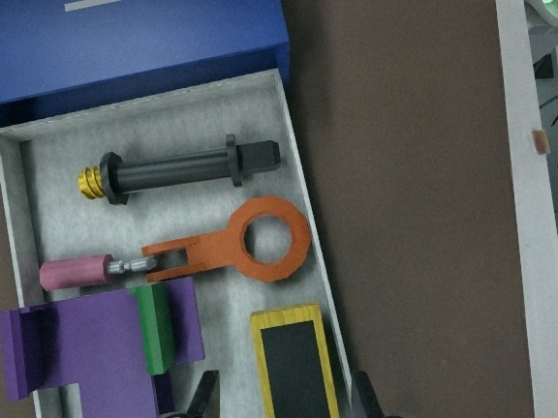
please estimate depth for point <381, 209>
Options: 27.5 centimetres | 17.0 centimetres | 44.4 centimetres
27.5 centimetres
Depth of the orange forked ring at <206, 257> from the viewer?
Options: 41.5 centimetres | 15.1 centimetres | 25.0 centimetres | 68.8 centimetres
25.0 centimetres
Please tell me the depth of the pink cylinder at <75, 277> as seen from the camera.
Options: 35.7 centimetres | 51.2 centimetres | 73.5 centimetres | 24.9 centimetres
24.9 centimetres
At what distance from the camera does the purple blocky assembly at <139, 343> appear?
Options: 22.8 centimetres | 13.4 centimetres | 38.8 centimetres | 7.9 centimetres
22.8 centimetres
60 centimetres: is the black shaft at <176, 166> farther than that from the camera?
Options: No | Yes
No
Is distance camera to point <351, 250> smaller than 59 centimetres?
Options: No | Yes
Yes
